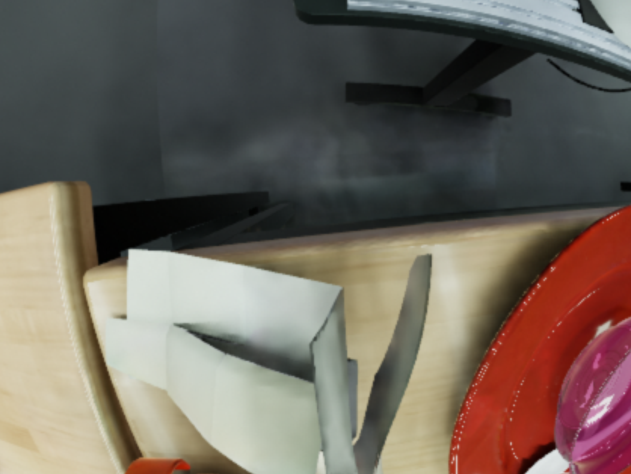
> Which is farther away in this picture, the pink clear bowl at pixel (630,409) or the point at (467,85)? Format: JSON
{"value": "point at (467,85)"}
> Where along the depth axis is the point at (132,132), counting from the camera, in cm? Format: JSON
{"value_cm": 111.3}
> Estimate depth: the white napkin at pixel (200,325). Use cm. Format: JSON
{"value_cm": 16.2}
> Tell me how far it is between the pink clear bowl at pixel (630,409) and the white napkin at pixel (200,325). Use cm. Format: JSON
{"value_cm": 30.3}
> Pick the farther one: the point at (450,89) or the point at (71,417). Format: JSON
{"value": "point at (450,89)"}
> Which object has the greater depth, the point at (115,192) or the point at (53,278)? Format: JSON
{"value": "point at (115,192)"}
